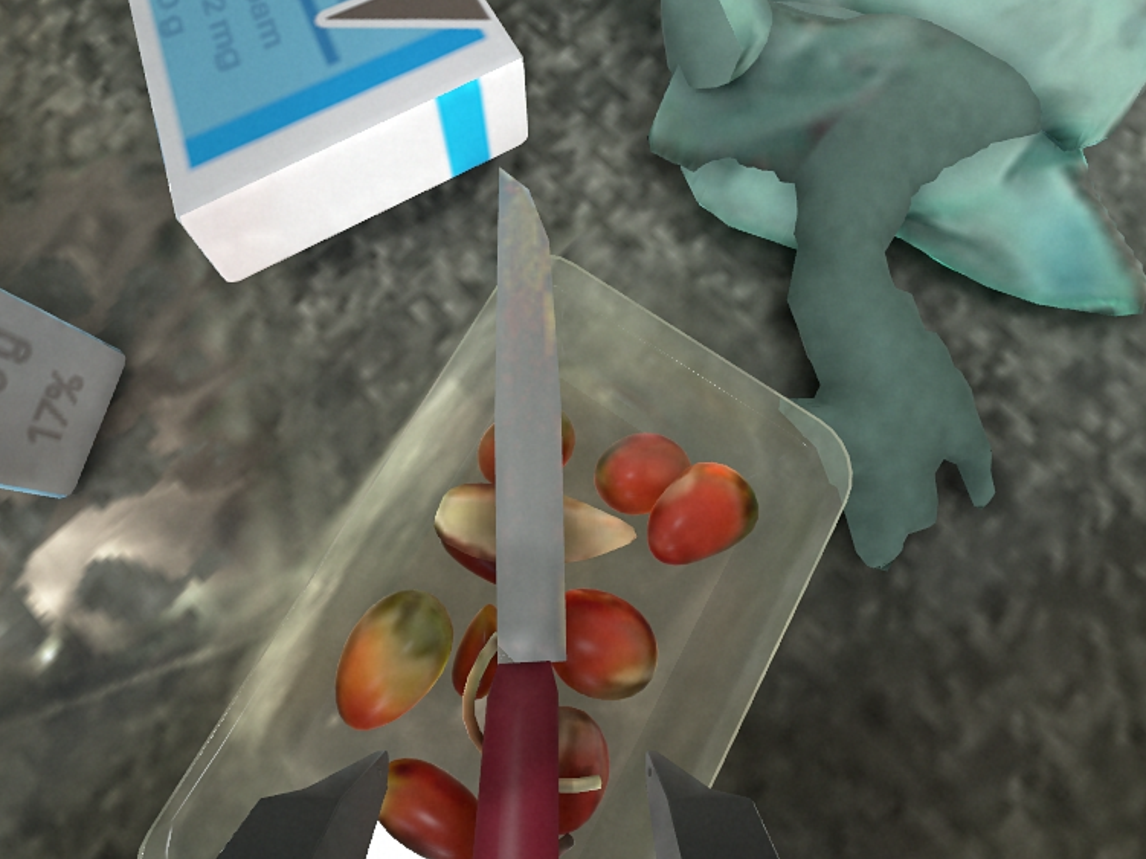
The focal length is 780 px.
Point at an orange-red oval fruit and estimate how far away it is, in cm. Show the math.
Position in the image: (374, 698)
Opposite edges: (344, 721), (437, 598)
Span in pixels = sqrt((437 - 344)^2 + (721 - 598)^2) = 154 px
Real span ≈ 3.3 cm
Depth = focal length * real span / span in pixels = 780 * 3.3 / 154 = 16.7 cm
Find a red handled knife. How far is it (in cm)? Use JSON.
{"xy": [525, 685], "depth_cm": 14.7}
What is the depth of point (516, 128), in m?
0.184
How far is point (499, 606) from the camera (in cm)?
15.6
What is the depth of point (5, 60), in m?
0.229
